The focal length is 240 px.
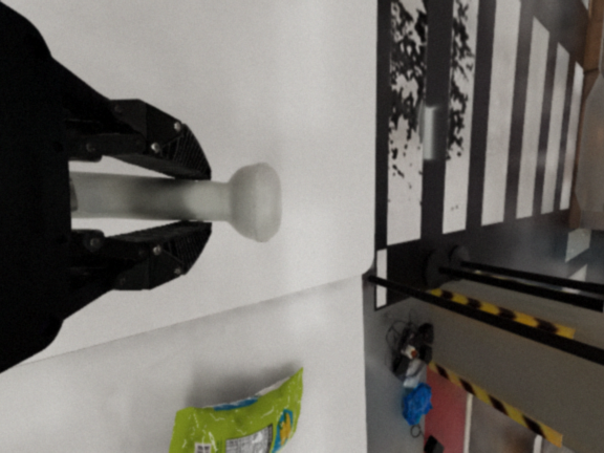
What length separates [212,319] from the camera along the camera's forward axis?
14.25 inches

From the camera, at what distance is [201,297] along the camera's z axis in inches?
12.16

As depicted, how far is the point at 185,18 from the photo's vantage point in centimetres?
27.2

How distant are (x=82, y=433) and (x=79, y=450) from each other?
0.02 m

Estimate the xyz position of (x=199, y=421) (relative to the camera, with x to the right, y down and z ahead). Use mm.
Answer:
(-130, 251, 304)

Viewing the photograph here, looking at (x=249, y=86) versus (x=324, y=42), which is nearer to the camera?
(x=249, y=86)

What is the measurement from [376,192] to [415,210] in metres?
0.46

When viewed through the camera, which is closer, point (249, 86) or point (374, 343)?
point (249, 86)

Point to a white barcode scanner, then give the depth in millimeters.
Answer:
[103, 192], 141 millimeters

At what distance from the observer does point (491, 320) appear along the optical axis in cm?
102.2

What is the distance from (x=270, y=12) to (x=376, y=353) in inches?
77.23

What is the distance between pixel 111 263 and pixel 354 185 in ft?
1.28

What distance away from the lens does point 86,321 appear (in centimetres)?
24.8

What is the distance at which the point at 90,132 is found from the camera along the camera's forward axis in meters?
0.09

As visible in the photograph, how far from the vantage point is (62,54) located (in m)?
0.22

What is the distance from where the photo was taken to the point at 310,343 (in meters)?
0.47

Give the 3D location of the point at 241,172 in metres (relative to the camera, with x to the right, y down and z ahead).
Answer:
(-0.043, -0.039, 0.172)

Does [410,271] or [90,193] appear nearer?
[90,193]
